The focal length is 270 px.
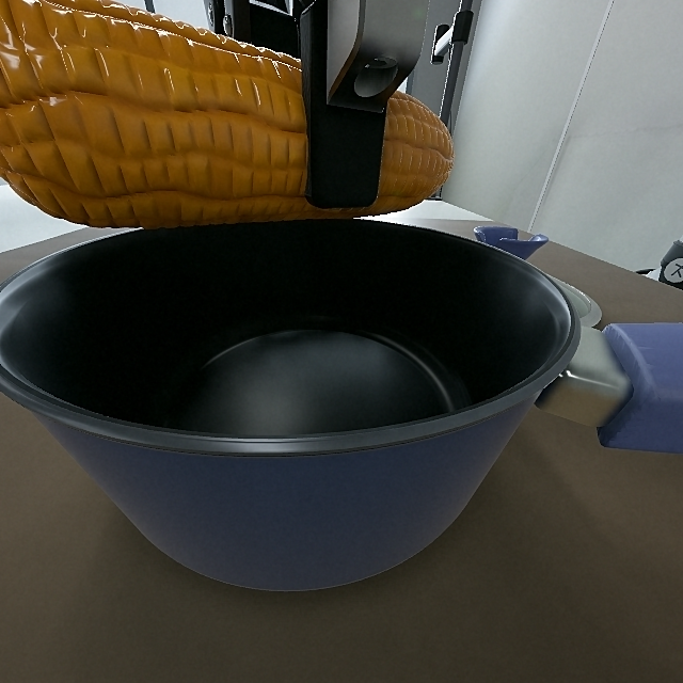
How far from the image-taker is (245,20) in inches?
3.22

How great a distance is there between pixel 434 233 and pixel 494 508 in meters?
0.13

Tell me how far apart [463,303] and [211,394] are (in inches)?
5.54

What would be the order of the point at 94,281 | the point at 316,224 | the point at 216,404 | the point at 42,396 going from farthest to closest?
the point at 316,224, the point at 216,404, the point at 94,281, the point at 42,396

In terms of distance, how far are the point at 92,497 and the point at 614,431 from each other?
0.550 feet

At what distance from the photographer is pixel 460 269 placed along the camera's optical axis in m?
0.14

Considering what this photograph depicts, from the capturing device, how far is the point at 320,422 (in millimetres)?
133

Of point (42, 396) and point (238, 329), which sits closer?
point (42, 396)

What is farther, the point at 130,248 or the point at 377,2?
the point at 130,248

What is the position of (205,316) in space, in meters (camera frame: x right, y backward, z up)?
(-0.084, -0.169, 0.015)

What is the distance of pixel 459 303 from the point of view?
0.15 m

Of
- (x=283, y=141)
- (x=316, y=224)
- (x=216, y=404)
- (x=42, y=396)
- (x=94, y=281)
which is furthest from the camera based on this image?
(x=316, y=224)

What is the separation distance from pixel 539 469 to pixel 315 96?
0.16 meters

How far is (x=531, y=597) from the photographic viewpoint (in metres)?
0.08

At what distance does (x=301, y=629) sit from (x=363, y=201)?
0.401 feet

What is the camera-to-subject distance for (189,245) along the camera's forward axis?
0.15m

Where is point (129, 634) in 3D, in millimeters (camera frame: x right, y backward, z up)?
(-57, -74, -79)

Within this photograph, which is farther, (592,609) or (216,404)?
(216,404)

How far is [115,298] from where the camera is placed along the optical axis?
116 millimetres

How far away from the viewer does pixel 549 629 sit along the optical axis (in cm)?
7.9

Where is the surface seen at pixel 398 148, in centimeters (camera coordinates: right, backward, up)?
(1.7, -8.3, 5.8)

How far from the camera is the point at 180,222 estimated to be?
7.1 centimetres

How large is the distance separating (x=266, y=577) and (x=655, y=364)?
0.10 metres
